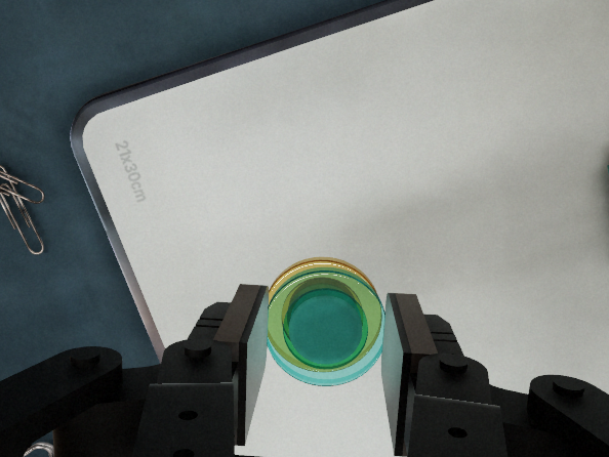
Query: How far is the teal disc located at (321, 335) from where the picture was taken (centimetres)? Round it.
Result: about 16 cm
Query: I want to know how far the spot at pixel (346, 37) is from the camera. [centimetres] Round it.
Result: about 19 cm
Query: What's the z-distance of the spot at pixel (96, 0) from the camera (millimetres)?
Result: about 200 mm
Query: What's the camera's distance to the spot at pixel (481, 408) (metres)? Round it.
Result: about 0.09 m
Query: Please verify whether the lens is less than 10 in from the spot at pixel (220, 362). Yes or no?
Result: yes
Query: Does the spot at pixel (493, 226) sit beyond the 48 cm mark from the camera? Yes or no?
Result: no
